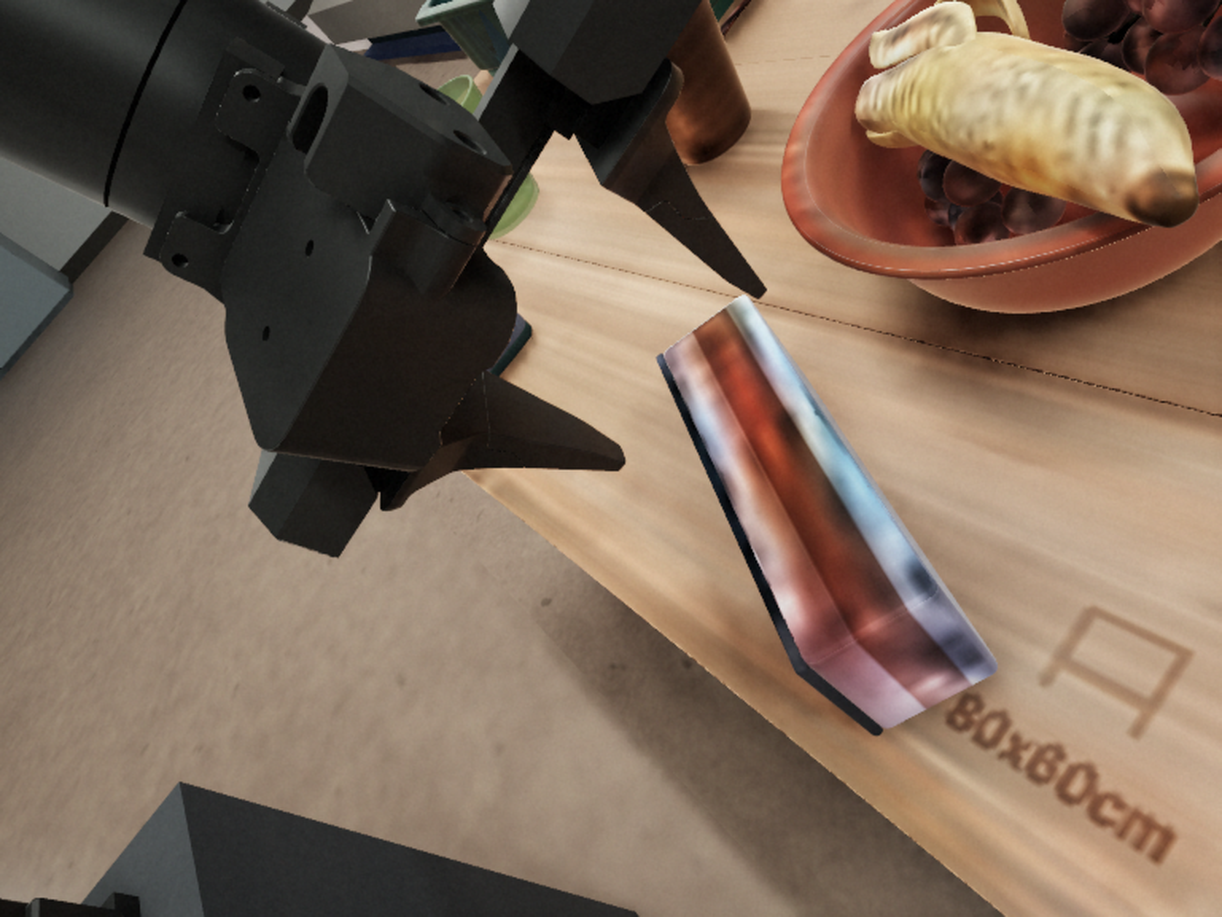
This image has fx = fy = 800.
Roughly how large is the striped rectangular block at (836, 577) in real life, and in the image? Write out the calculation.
Real size ≈ 14.2 cm
Edges: (677, 341), (925, 709)
Size in pixels = √((925 − 677)² + (709 − 341)²) = 444 px
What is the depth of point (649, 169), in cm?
19.1
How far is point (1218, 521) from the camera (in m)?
0.21
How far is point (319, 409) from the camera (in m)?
0.14
